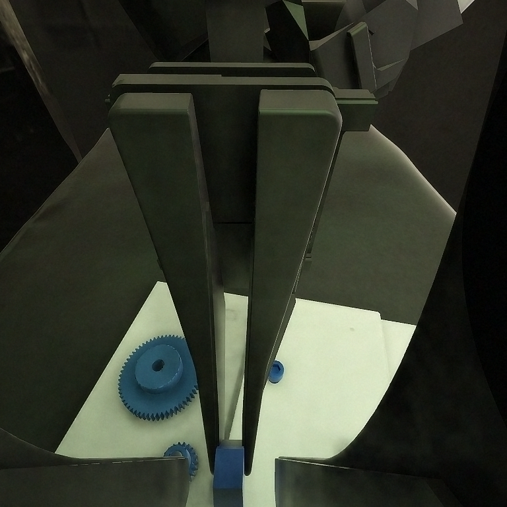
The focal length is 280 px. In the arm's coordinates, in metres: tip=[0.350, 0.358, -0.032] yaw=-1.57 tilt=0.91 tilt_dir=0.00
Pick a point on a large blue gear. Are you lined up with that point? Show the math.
Large blue gear: at (142, 380)
Going straight down, the gripper lands at: (235, 482)
Gap right in the picture ≈ -0.072 m
Gap up in the picture ≈ 0.063 m
Picture right, in the arm's axes = (cos(yaw), sin(yaw)) = (cos(-1.57), sin(-1.57)) = (0.001, -1.000)
Picture up, in the arm's axes = (-sin(yaw), cos(yaw)) = (1.000, 0.001)
Move = gap right × picture right + gap up × picture up = -0.072 × (0.001, -1.000) + 0.063 × (1.000, 0.001) = (0.063, 0.072) m
Target = tip + move = (0.350, 0.358) + (0.063, 0.072) = (0.413, 0.430) m
Distance to move = √(0.063² + 0.072²) = 0.096 m
Lined up (within 0.02 m)? 0.096 ≥ 0.02, so no
